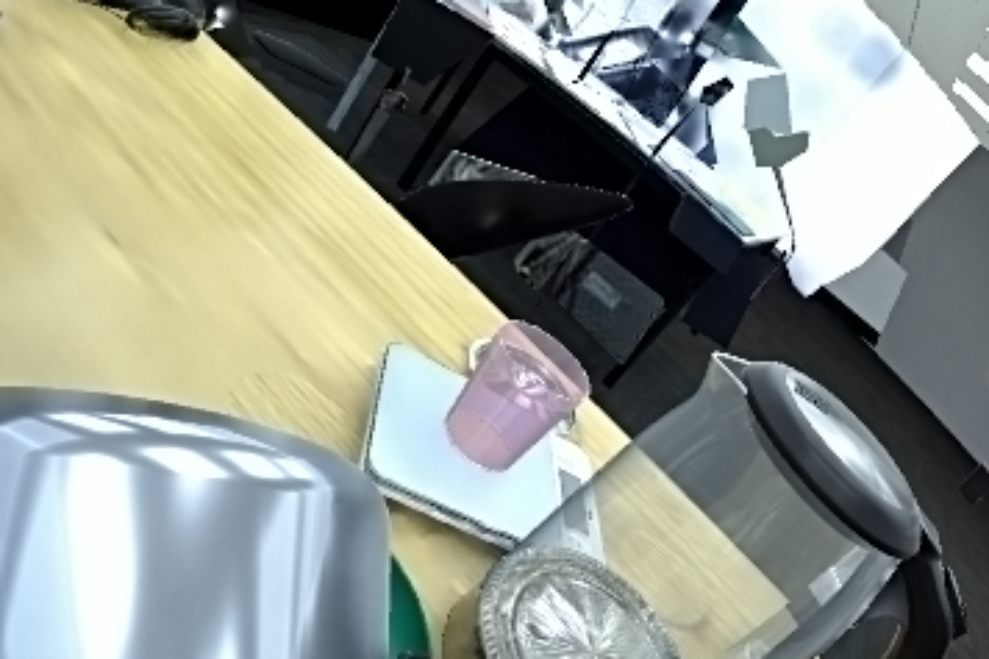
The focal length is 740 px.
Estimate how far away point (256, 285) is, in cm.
56.6
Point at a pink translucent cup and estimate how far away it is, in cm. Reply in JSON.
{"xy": [498, 415], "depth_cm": 48.0}
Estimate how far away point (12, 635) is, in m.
0.083
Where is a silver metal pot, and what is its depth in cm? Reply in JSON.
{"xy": [215, 646], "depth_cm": 9.6}
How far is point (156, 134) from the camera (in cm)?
64.8
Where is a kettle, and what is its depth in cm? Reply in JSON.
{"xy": [807, 524], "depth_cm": 27.4}
